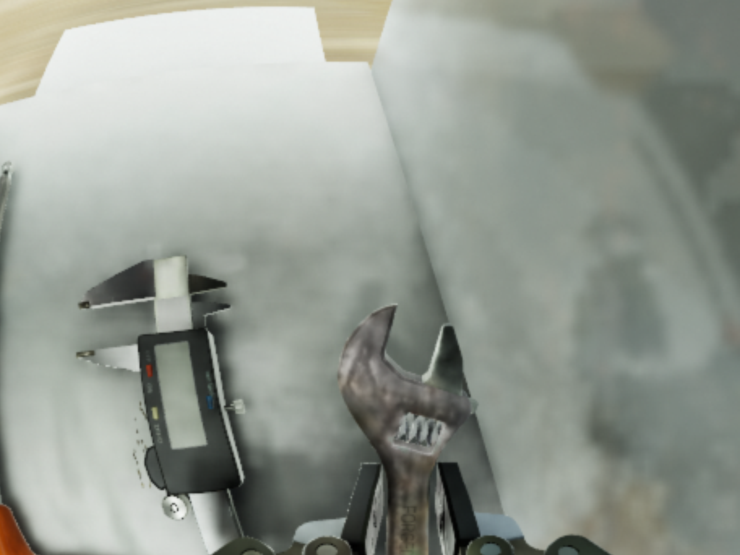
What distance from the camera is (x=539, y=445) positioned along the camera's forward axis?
0.405 ft

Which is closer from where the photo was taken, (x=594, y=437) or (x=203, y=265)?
(x=594, y=437)

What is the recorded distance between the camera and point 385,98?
21.6 cm

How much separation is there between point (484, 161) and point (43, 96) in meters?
0.270

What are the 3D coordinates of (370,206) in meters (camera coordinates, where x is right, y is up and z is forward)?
(0.000, 0.035, 0.195)

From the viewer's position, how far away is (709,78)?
0.049 metres

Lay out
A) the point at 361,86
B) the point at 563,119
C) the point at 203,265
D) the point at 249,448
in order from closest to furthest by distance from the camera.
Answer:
the point at 563,119
the point at 249,448
the point at 203,265
the point at 361,86

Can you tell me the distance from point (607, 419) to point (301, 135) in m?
0.192

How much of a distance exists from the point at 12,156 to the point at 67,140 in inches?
1.63

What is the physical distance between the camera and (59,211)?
0.158 metres

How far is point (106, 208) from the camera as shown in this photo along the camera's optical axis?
6.49 inches

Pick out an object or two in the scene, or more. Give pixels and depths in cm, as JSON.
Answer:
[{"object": "digital caliper", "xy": [171, 400], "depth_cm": 13.0}, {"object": "wrench", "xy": [388, 398], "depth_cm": 11.6}]

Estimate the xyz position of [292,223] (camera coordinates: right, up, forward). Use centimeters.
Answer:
(-3.7, 2.5, 18.3)

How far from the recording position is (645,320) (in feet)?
0.253

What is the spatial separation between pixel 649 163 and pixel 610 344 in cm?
4.7

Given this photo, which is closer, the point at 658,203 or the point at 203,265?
the point at 658,203

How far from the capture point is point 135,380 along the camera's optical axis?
0.143 meters

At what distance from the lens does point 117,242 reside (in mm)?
161
